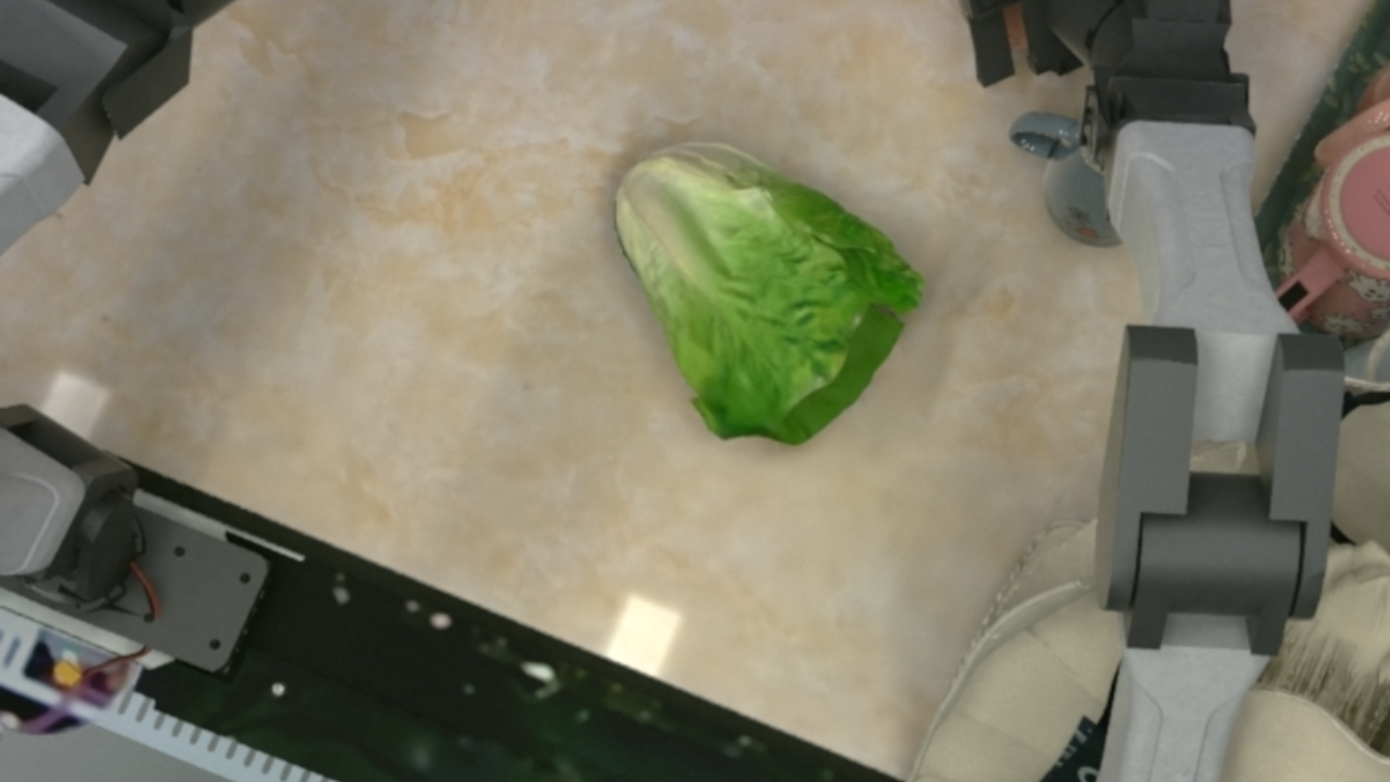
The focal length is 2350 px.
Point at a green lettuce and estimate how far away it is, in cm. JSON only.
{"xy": [789, 296], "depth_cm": 128.7}
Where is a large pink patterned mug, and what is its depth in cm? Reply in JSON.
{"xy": [1342, 274], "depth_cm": 128.1}
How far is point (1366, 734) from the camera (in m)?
1.24
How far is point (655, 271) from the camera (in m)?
1.31
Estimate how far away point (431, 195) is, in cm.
138.5
